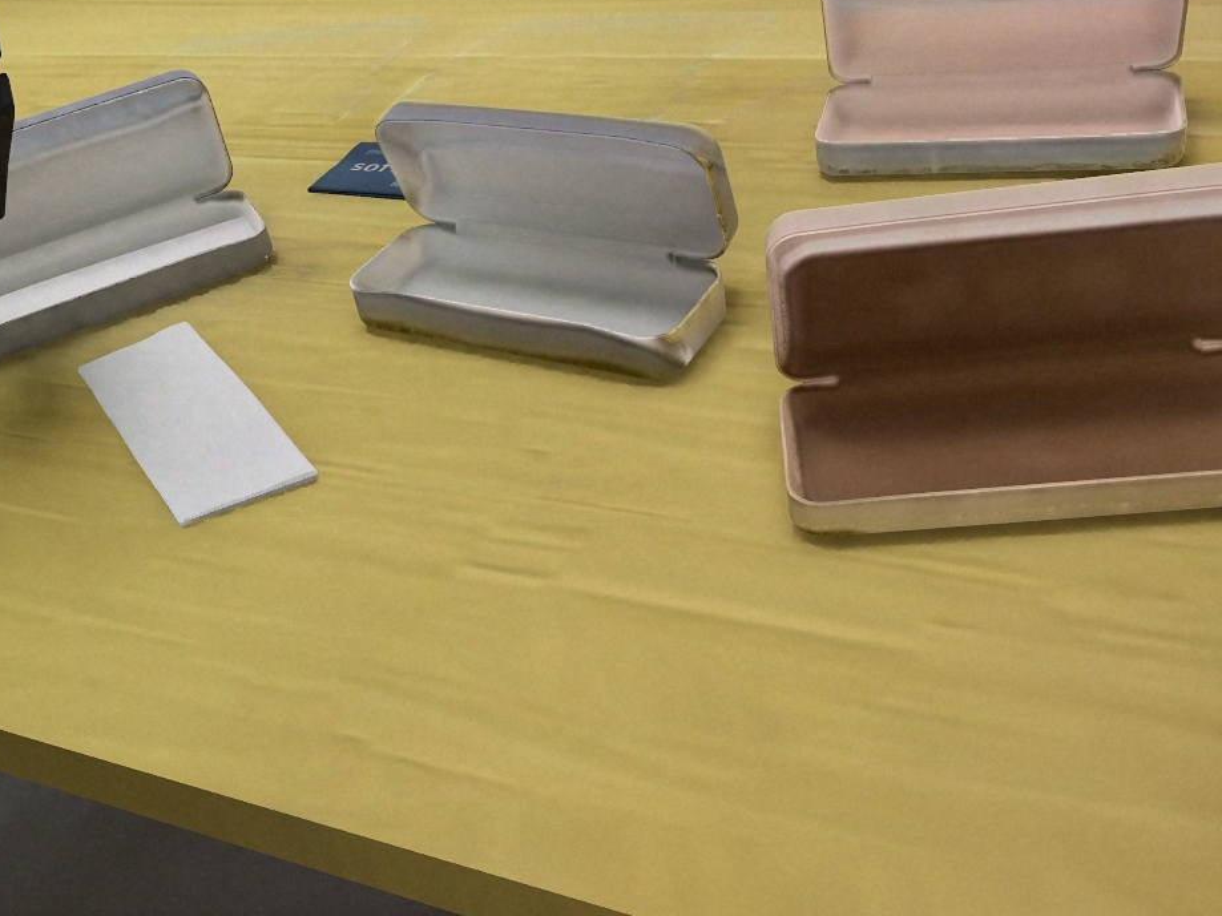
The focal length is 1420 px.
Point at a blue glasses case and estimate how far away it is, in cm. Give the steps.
Pixel: (948, 23)
Edges: (827, 58), (1182, 50)
Span in pixels = sqrt((1182 - 827)^2 + (58 - 50)^2) = 355 px
Physical span: about 16.0 cm
Distance from the camera = focal length * physical span / span in pixels = 1420 * 16.0 / 355 = 64.0 cm
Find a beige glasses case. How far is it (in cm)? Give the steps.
Pixel: (967, 376)
Edges: (991, 188), (1016, 522)
Span in pixels = sqrt((1016 - 991)^2 + (522 - 188)^2) = 335 px
Physical span: about 10.6 cm
Distance from the camera = focal length * physical span / span in pixels = 1420 * 10.6 / 335 = 44.9 cm
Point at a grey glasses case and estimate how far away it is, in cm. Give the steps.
Pixel: (591, 250)
Edges: (527, 357), (568, 113)
Span in pixels = sqrt((568 - 527)^2 + (357 - 113)^2) = 247 px
Physical span: about 9.9 cm
Distance from the camera = focal length * physical span / span in pixels = 1420 * 9.9 / 247 = 56.9 cm
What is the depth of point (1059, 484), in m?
0.437
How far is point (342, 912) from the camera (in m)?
1.264
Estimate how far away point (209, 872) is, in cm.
132.6
